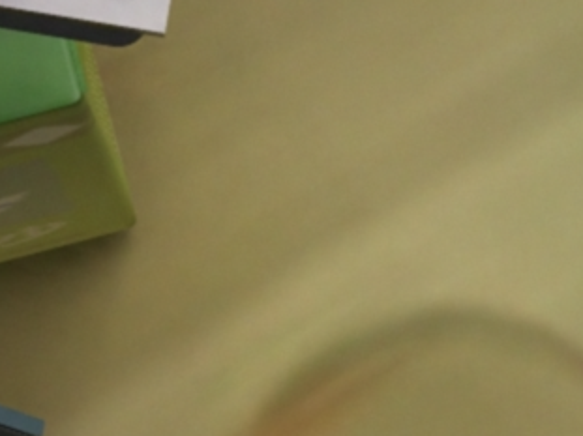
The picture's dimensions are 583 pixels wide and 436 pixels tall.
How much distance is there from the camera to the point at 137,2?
28.9 centimetres

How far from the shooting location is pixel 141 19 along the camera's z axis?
0.946ft

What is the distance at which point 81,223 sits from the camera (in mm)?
452

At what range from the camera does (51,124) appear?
0.378 m
